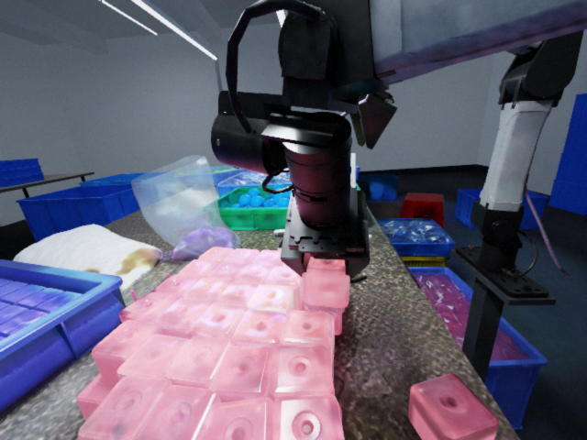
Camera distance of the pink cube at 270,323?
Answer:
About 12.2 inches.
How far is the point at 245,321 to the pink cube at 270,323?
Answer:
About 1.2 inches.
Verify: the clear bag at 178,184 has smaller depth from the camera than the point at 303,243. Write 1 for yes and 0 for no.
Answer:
0
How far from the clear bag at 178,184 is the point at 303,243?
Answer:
About 20.3 inches.
